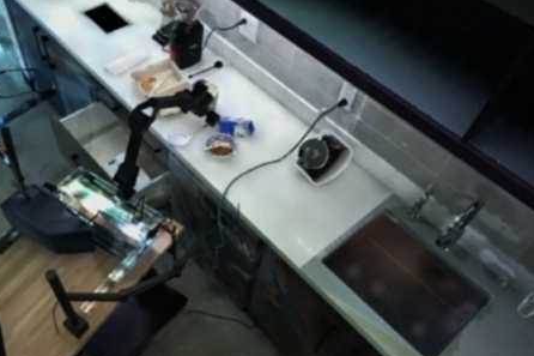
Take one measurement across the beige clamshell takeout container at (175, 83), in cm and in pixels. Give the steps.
True span ≈ 23.8 cm
Edges: (136, 85), (182, 73)
Apparent span = √((182 − 136)² + (85 − 73)²) = 48 px
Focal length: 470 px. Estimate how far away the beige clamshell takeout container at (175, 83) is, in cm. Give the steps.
Depth = focal length × true span / apparent span = 470 × 23.8 / 48 = 233.0 cm
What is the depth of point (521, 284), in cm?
176.0
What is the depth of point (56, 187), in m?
2.065
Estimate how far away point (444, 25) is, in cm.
147.9
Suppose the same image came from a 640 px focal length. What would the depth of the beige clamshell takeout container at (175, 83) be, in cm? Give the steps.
Depth = focal length × true span / apparent span = 640 × 23.8 / 48 = 317.3 cm
